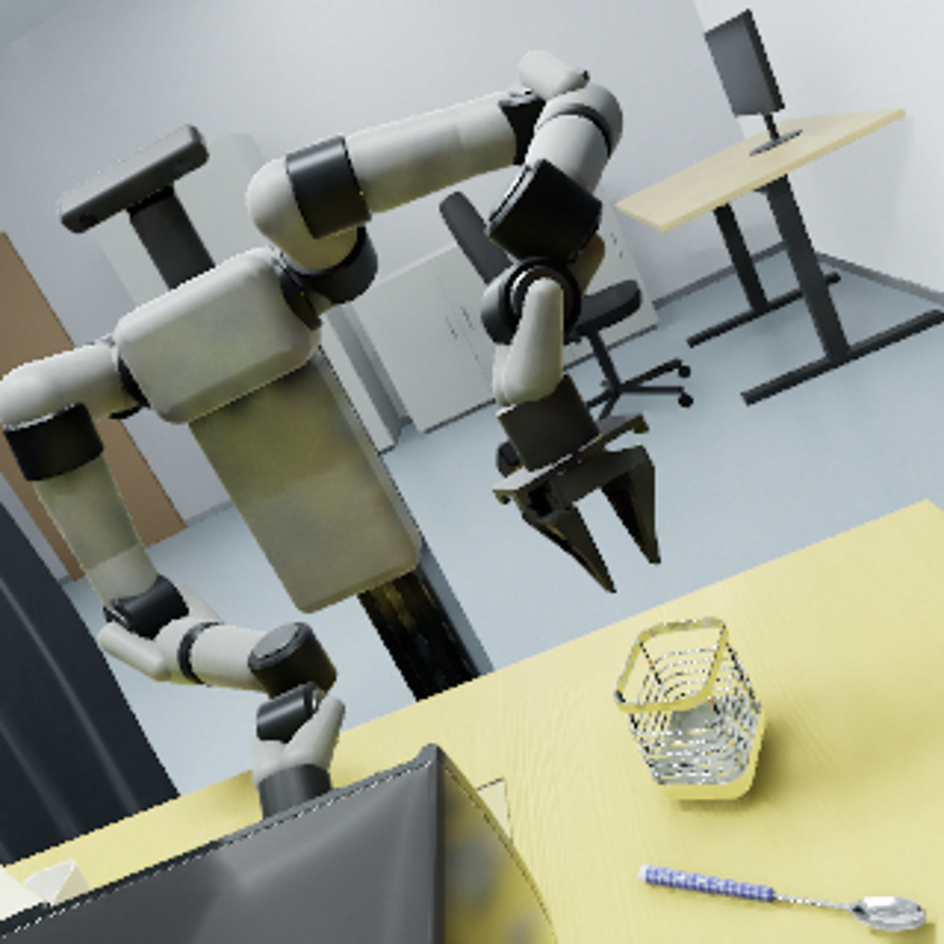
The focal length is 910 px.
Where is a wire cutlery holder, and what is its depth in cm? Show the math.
Position in the image: (685, 759)
Edges: (653, 625), (731, 798)
Size in the image = sqrt((731 - 653)**2 + (798 - 625)**2) = 190 px
Actual size ~ 14.5 cm
Distance = focal length * actual size / size in the image = 910 * 14.5 / 190 = 69.4 cm
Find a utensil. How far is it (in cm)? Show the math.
Position in the image: (871, 915)
Edges: (640, 881), (926, 917)
Size in the image = sqrt((926 - 640)**2 + (917 - 881)**2) = 288 px
Actual size ~ 18.2 cm
Distance = focal length * actual size / size in the image = 910 * 18.2 / 288 = 57.5 cm
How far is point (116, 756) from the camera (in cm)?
226.3
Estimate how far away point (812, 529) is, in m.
2.336
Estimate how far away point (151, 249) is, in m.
0.994
